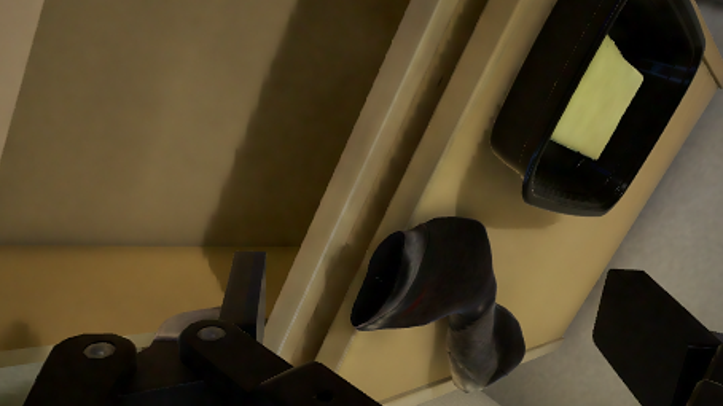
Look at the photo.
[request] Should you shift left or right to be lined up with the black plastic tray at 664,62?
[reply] right
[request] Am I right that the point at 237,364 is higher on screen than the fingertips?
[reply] no
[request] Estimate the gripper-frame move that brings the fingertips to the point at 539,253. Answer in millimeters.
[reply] right by 178 millimeters; down by 162 millimeters; forward by 375 millimeters
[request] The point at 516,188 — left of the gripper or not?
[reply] no
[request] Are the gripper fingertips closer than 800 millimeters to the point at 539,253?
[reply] yes
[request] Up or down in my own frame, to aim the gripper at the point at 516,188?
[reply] down
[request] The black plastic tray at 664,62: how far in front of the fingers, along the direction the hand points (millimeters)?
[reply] 342 millimeters
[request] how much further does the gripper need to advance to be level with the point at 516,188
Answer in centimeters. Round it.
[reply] 29 centimeters
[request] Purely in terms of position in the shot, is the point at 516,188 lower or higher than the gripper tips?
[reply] higher
